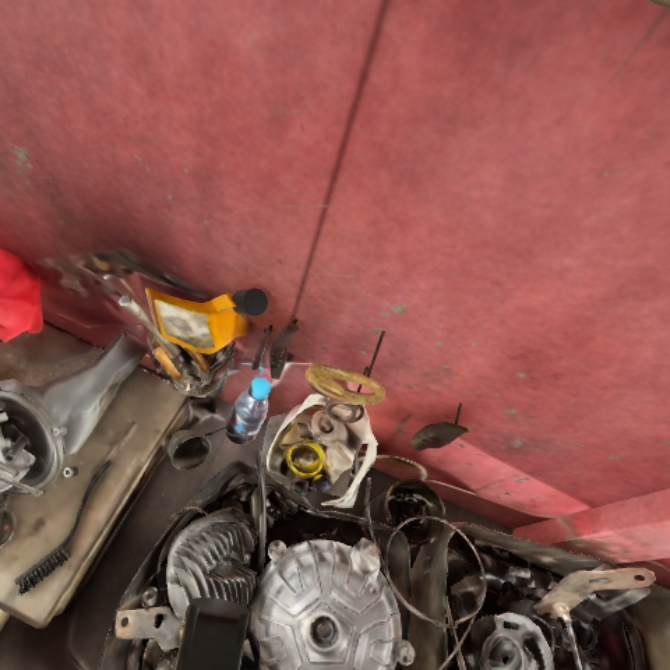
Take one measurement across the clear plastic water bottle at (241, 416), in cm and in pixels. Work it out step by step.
Physical span ≈ 4.7 cm
Endpoints: (231, 411), (261, 426)
Span in the image = √((261 - 231)² + (426 - 411)²) = 34 px
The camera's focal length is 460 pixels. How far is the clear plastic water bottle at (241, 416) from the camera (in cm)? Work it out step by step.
Distance = focal length × physical span / span in the image = 460 × 4.7 / 34 = 63.6 cm
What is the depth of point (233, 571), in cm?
57.9
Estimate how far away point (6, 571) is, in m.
0.540
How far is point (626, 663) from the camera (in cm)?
66.6
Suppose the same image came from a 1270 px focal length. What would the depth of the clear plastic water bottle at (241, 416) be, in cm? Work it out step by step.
Distance = focal length × physical span / span in the image = 1270 × 4.7 / 34 = 175.6 cm
